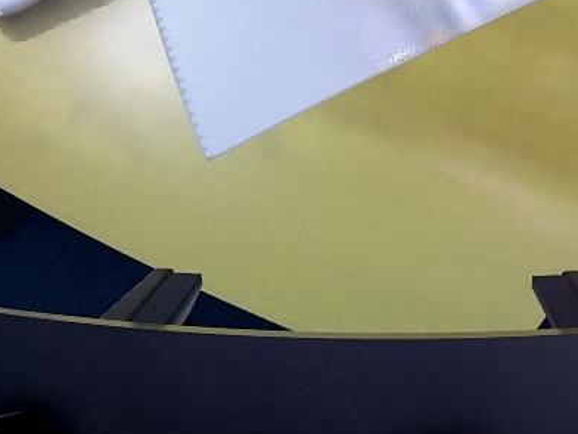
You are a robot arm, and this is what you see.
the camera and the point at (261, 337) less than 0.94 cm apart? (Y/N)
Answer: N
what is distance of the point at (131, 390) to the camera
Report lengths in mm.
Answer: About 20 mm from the camera.
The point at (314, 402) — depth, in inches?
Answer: About 0.7 in.
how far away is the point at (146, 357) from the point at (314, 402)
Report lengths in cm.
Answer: Roughly 0.6 cm in a straight line.
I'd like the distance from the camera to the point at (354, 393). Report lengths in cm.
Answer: The camera is 1.9 cm from the point at (354, 393).
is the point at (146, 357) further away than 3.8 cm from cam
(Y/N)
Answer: N
